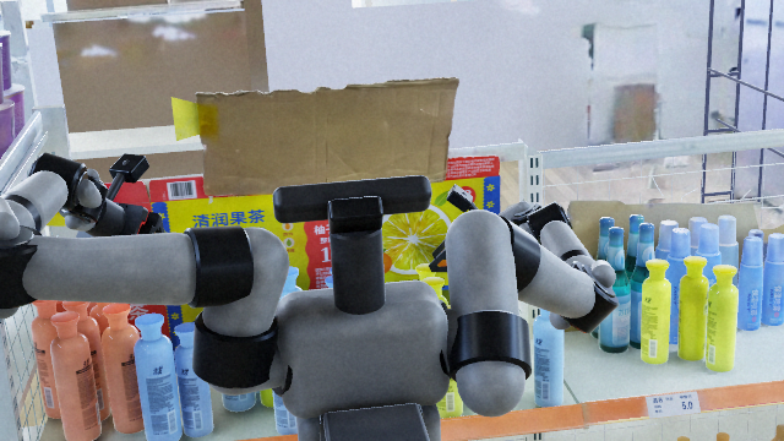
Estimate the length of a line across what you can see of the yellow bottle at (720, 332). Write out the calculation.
Physical size ≈ 15.9 cm
Endpoints: (719, 372), (723, 286)
Apparent size = sqrt((723 - 719)^2 + (372 - 286)^2) = 86 px
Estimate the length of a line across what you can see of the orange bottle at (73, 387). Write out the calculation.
Physical size ≈ 6.1 cm
Endpoints: (56, 391), (95, 384)
Apparent size = sqrt((95 - 56)^2 + (391 - 384)^2) = 40 px
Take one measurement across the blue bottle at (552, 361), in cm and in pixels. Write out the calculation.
Physical size ≈ 4.9 cm
Endpoints: (533, 361), (563, 361)
Apparent size = 563 - 533 = 30 px
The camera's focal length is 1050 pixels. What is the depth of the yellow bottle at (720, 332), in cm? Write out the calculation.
Depth = focal length * physical size / apparent size = 1050 * 15.9 / 86 = 194.1 cm
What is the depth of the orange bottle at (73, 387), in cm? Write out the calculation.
Depth = focal length * physical size / apparent size = 1050 * 6.1 / 40 = 160.1 cm
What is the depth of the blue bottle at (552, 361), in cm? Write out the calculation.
Depth = focal length * physical size / apparent size = 1050 * 4.9 / 30 = 171.5 cm
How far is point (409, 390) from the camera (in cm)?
121.6
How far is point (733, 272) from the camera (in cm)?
180.7
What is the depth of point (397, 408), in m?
1.187
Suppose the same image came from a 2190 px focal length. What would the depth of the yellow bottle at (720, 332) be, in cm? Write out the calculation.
Depth = focal length * physical size / apparent size = 2190 * 15.9 / 86 = 404.9 cm
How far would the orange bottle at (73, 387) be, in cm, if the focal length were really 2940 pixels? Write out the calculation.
Depth = focal length * physical size / apparent size = 2940 * 6.1 / 40 = 448.4 cm
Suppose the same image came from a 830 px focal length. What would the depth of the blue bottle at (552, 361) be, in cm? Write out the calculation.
Depth = focal length * physical size / apparent size = 830 * 4.9 / 30 = 135.6 cm
